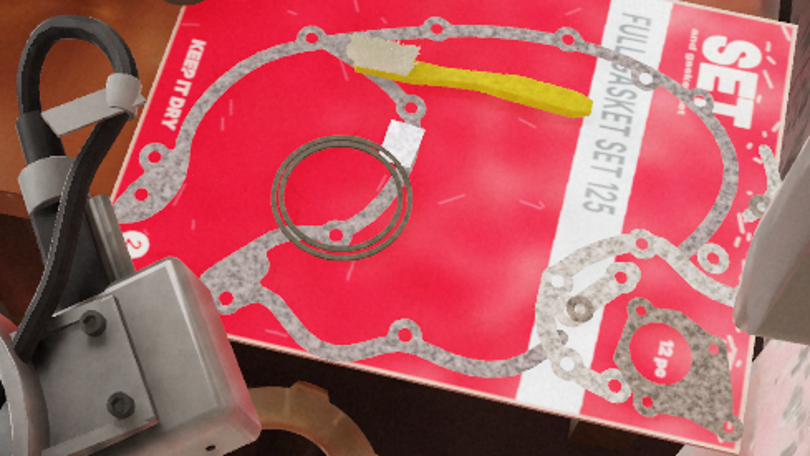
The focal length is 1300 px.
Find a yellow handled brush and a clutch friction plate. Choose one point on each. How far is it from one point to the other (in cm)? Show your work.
Yellow handled brush: at (370, 62), depth ~ 62.0 cm
Clutch friction plate: at (340, 441), depth ~ 53.3 cm
Gap across the image ~ 17.9 cm
Depth gap = 62.0 - 53.3 = 8.7 cm
Distance = sqrt(gap across the image**2 + depth gap**2) = sqrt(17.9**2 + 8.7**2) = 19.9 cm
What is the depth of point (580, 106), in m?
0.618
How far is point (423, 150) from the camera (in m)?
0.615
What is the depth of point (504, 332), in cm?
58.2
